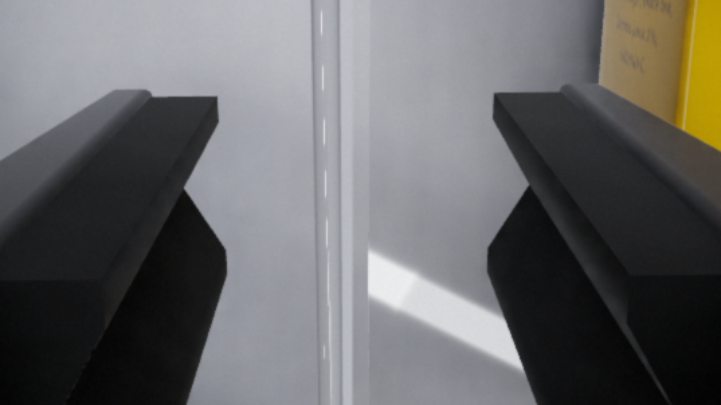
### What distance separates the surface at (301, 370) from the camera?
around 18.9 cm

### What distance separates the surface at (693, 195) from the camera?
around 6.7 cm

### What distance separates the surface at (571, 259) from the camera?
around 8.8 cm

